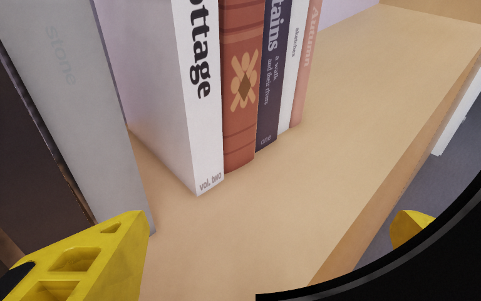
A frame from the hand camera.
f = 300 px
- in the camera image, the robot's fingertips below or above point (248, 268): above
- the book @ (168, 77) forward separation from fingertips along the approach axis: 145 millimeters
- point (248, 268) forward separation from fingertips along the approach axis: 51 millimeters
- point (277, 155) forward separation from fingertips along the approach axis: 194 millimeters
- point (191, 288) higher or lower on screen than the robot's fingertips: lower
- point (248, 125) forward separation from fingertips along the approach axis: 179 millimeters
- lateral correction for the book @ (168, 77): left
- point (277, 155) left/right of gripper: right
